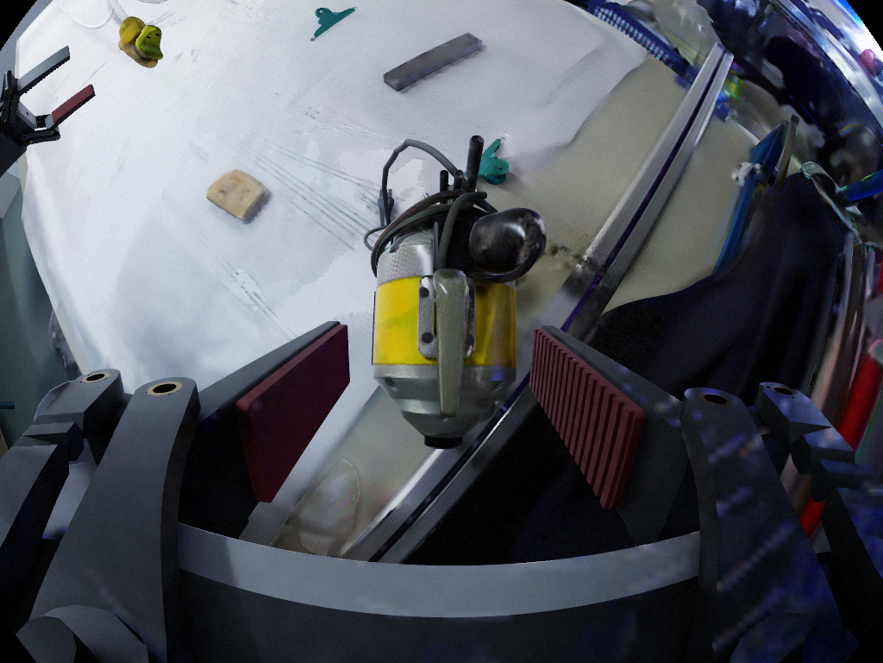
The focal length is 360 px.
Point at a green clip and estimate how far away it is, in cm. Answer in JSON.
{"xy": [491, 173], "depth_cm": 54.2}
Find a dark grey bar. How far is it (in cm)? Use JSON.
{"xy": [450, 49], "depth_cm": 59.2}
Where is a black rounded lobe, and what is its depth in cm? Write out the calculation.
Position in the image: (508, 229)
Endpoints: (505, 282), (509, 209)
Size in pixels = sqrt((509 - 505)**2 + (282 - 209)**2) = 73 px
Physical size ~ 4.3 cm
Distance = focal length * physical size / size in pixels = 360 * 4.3 / 73 = 21.2 cm
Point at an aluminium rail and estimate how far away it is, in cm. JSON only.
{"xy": [435, 485], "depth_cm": 50.0}
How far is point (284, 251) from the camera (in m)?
0.550
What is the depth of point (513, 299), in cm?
26.5
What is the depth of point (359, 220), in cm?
55.7
